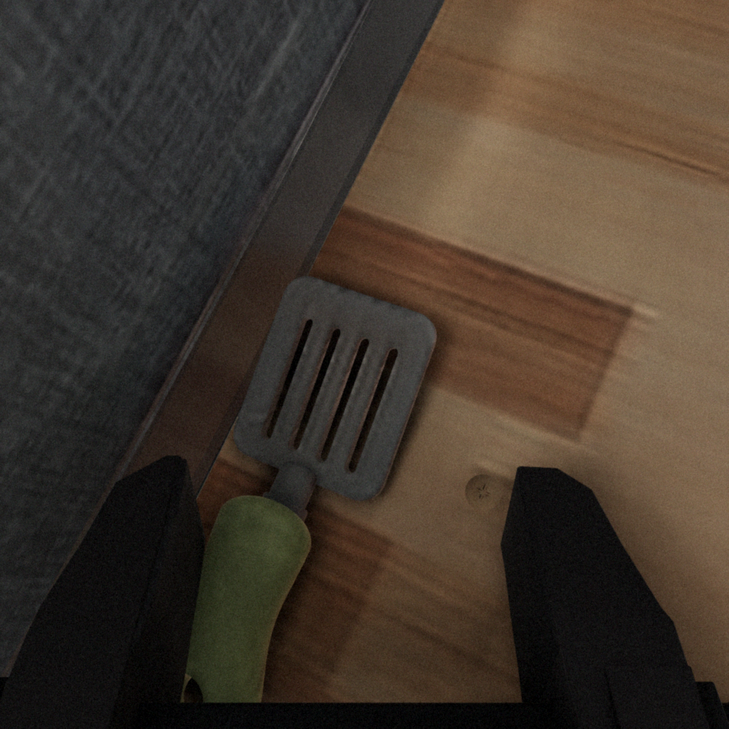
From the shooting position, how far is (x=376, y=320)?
147mm

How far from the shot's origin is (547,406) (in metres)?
0.148

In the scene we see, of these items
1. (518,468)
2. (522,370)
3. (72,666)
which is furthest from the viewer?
(522,370)

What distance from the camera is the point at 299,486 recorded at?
0.144 m

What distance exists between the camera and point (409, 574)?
0.143 meters

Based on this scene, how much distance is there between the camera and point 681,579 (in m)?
0.135

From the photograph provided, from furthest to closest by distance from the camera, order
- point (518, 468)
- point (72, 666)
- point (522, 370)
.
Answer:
point (522, 370) → point (518, 468) → point (72, 666)

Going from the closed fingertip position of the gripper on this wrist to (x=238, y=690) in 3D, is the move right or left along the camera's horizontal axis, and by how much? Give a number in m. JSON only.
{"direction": "left", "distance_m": 0.019}

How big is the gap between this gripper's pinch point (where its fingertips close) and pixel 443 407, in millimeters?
32

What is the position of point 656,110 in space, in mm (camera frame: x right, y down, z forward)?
(63, -55, 162)

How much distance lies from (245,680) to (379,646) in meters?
0.027

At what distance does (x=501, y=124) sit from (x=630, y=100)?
2.8 cm

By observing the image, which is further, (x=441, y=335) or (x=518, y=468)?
(x=441, y=335)

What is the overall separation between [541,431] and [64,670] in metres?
0.093

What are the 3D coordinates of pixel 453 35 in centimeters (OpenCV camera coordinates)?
(2.1, -7.7, 17.5)

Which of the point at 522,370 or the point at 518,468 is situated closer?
the point at 518,468

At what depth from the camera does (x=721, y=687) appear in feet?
0.425

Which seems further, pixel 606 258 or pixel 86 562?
pixel 606 258

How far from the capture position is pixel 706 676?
130 millimetres

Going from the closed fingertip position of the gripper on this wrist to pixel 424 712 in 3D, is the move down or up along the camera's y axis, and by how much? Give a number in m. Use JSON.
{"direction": "down", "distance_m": 0.021}

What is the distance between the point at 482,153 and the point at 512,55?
0.086 feet

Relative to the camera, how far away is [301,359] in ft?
0.490

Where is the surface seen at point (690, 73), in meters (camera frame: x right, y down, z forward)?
(0.071, -0.063, 0.163)

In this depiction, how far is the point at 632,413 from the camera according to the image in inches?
5.70

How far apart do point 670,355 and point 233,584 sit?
93mm

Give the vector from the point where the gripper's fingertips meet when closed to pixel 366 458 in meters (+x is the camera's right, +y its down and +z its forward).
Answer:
(0.002, -0.005, 0.016)

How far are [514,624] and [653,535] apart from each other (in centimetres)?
3.6
